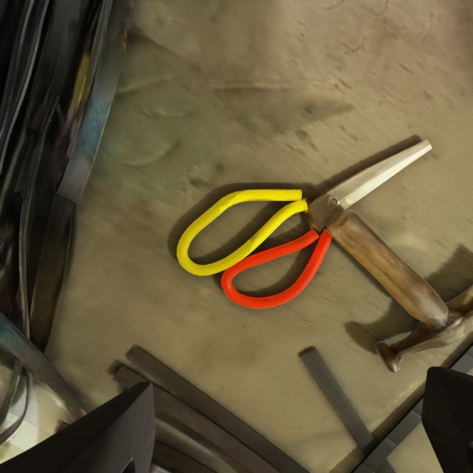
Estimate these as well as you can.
How far does the hand need to go straight ahead to be even with the scissors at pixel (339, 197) in cm? Leave out the unit.
21.2
What is the current distance between the fingertips and the hammer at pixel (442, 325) in cm? Leave out the unit.
26.5
my fingertips and the curved strip at pixel (36, 358), less than 20 centimetres apart?
No
Is the separation between the long dark strip at pixel (196, 420) and the tool tip below 15 centimetres?
No
Looking at this wrist-camera photo, should the end effector go up or down to be pointed right at the black strip at pixel (378, 452)?
down
